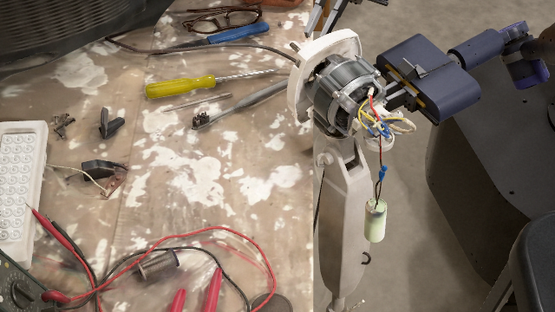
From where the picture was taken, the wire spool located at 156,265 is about 1.14 m away.
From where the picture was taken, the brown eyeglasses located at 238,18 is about 1.50 m away.
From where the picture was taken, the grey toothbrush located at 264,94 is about 1.37 m away.
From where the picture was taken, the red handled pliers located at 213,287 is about 1.12 m away.
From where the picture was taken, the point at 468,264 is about 2.17 m away.
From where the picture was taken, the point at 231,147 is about 1.31 m away.
